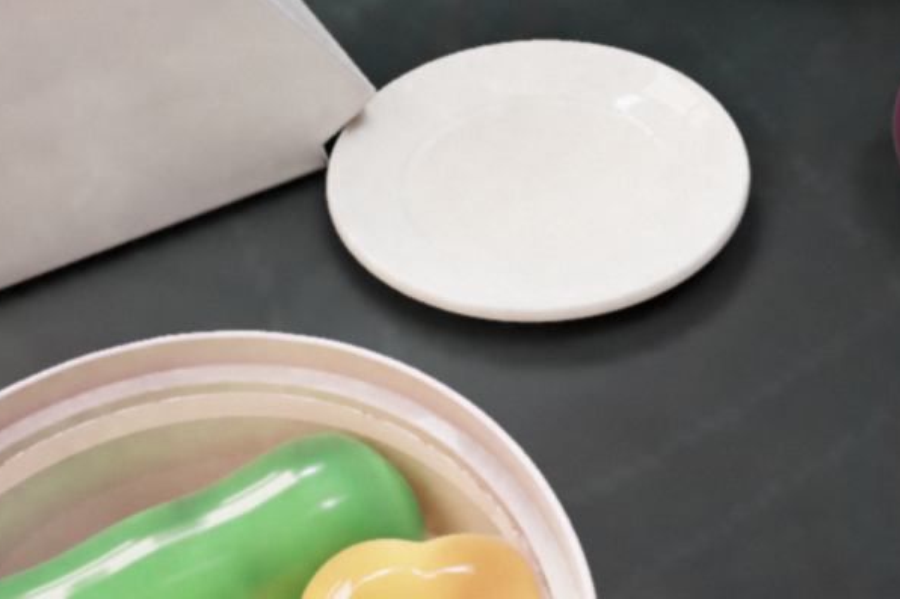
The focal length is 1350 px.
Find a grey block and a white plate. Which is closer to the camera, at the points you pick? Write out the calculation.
Grey block: pixel (129, 9), depth ≈ 28.6 cm
White plate: pixel (422, 198), depth ≈ 32.4 cm
Comparison: 28.6 < 32.4
Answer: grey block
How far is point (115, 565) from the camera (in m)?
0.20
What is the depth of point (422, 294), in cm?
29.1
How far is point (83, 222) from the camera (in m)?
0.31
